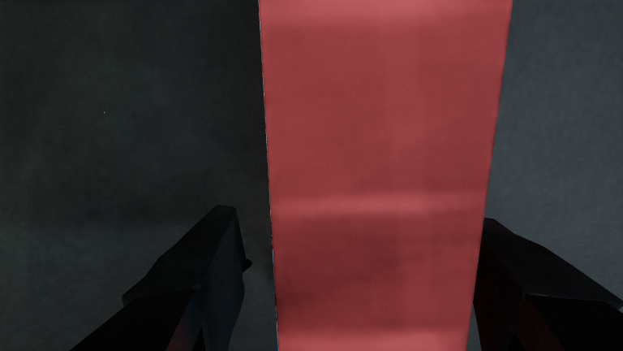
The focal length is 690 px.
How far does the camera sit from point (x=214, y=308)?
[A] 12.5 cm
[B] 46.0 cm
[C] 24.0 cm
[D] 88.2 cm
[A]
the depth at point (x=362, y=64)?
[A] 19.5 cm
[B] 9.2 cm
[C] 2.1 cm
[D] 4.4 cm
[B]
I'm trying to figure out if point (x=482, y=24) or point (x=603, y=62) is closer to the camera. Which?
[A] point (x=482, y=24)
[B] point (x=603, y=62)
[A]
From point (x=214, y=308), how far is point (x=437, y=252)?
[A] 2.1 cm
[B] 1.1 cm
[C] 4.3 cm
[C]
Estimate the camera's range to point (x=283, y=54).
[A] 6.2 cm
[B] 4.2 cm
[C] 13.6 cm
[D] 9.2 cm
[D]
